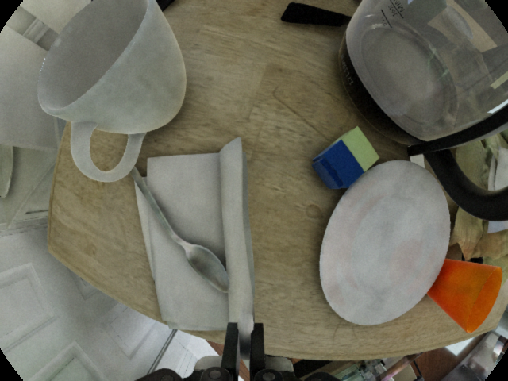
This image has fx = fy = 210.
Check the distance from my fingertips to the white plate at (x=378, y=269).
(1) 261 millimeters (2) 85 millimeters (3) 458 millimeters (4) 149 millimeters
(4)
Is the tool tip closer to the silver spoon at (x=210, y=263) or the white cup at (x=101, y=69)?
(1) the white cup (2) the silver spoon
(2)
Looking down the gripper's axis, how far ahead of the tips is the orange cup at (x=450, y=290)?
(1) 16 millimeters (2) 28 millimeters
(2)
can u tell if the orange cup at (x=450, y=290) is left or right of gripper
(1) left (2) right
(2)
